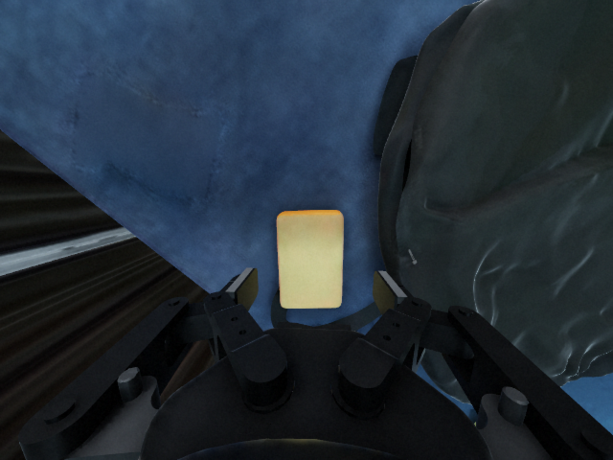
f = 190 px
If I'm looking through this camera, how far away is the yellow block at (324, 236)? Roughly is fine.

~20 cm

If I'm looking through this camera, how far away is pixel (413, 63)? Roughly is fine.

~19 cm

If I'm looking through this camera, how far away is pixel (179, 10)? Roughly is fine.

~18 cm

